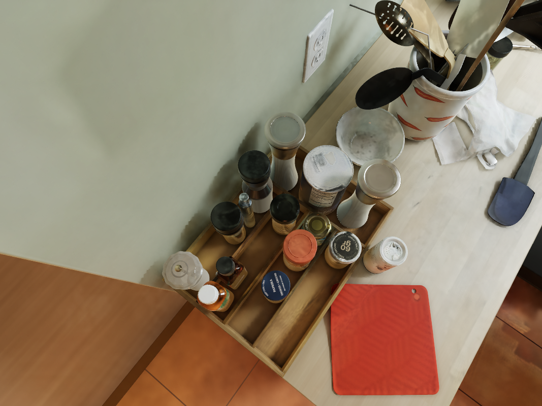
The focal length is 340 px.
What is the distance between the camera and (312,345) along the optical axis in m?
0.613

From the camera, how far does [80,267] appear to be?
0.396 metres

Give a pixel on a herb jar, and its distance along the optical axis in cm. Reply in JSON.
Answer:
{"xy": [281, 211], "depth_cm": 56.9}

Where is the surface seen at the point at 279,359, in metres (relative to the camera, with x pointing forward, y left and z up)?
(0.598, -0.016, -0.275)

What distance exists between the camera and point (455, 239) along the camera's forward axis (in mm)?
669

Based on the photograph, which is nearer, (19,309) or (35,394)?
(35,394)

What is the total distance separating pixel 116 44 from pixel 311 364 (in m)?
0.564

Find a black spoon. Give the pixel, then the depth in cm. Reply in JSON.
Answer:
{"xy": [404, 77], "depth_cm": 58.3}

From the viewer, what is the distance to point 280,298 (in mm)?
529

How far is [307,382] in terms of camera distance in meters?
0.594

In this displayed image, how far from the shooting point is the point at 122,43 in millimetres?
259

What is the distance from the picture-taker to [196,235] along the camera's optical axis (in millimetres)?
654

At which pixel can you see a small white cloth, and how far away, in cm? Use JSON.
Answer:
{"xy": [489, 125], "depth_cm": 69.3}

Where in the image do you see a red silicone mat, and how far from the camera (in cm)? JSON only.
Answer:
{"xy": [401, 359], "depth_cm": 59.9}

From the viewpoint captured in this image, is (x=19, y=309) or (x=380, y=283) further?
(x=19, y=309)

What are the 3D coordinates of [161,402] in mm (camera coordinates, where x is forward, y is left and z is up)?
(1406, 441, -812)

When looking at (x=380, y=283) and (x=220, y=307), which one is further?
(x=380, y=283)

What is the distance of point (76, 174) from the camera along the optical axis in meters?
0.303

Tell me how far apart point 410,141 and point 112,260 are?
628 millimetres

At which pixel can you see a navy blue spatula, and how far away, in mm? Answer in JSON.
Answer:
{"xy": [511, 206], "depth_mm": 677}

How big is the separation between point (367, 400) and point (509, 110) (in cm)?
68.3

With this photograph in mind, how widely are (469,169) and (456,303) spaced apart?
28.9 centimetres
